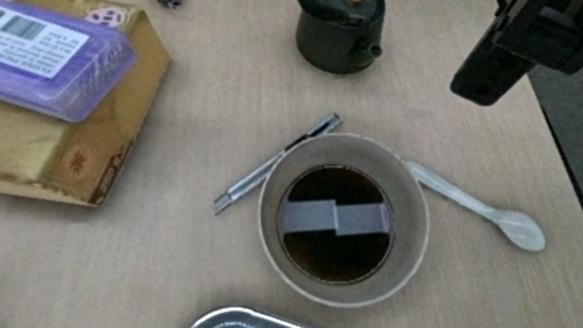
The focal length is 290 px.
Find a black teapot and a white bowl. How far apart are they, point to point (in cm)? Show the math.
Black teapot: at (324, 29), depth ≈ 27.6 cm
White bowl: at (333, 251), depth ≈ 22.2 cm
Gap in the image plane ≈ 19.3 cm
Depth gap = 27.6 − 22.2 = 5.4 cm
Distance = √(gap in the image plane² + depth gap²) = √(19.3² + 5.4²) = 20.0 cm
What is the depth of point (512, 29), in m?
0.084
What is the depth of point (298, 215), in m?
0.230
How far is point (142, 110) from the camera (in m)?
0.262
